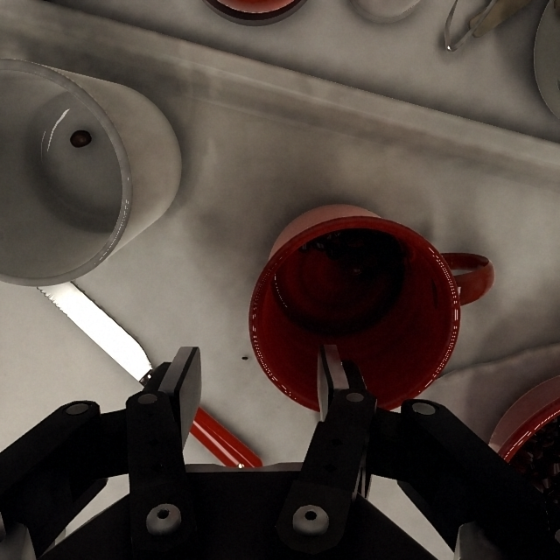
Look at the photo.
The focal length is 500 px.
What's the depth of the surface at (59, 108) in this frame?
About 0.254 m from the camera.
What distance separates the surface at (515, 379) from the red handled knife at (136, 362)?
About 0.231 m.
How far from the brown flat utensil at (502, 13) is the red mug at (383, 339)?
It comes to 0.177 m.
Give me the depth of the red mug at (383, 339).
I'd estimate 0.274 m.
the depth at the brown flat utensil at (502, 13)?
Close to 0.252 m.
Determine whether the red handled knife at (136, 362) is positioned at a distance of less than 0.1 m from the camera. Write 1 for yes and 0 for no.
0
